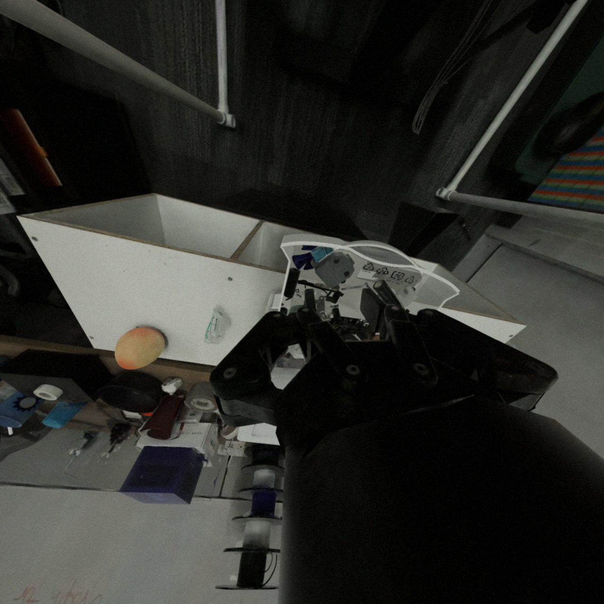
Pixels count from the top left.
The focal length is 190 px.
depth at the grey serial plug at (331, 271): 19.1 cm.
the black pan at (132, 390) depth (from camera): 67.9 cm.
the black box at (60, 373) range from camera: 51.6 cm.
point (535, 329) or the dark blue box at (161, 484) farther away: Point (535, 329).
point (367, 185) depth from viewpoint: 92.2 cm.
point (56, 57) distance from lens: 69.8 cm.
